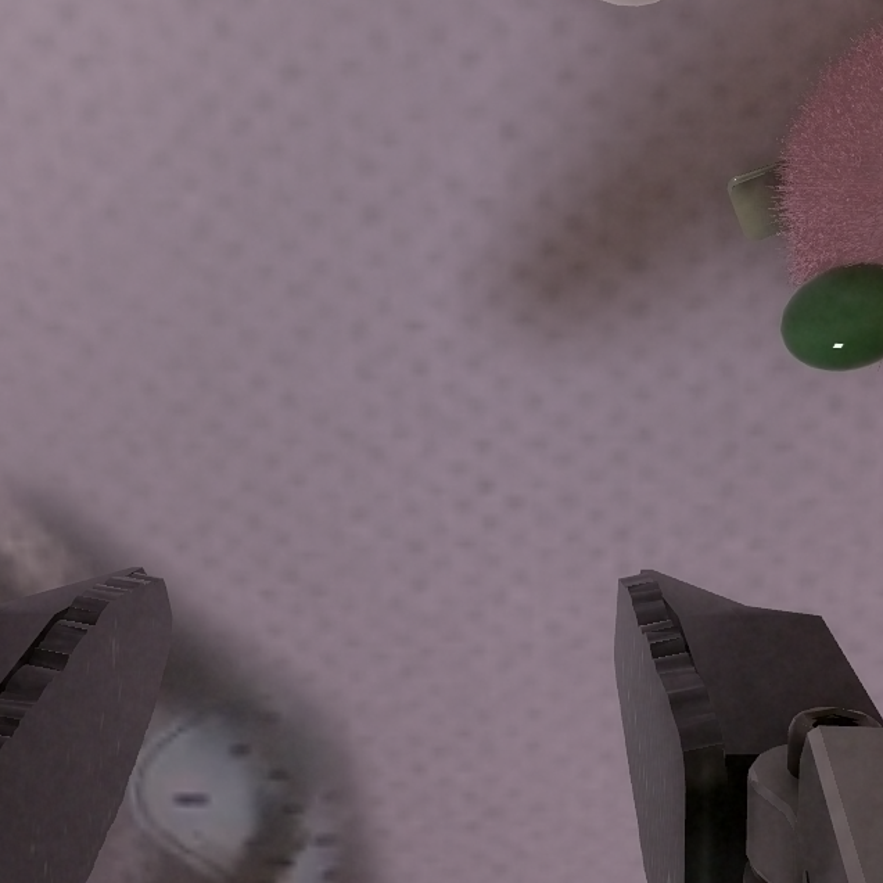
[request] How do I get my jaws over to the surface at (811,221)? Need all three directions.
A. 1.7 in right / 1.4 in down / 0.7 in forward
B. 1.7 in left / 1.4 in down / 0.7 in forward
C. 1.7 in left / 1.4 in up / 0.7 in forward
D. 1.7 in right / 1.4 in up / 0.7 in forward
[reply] D
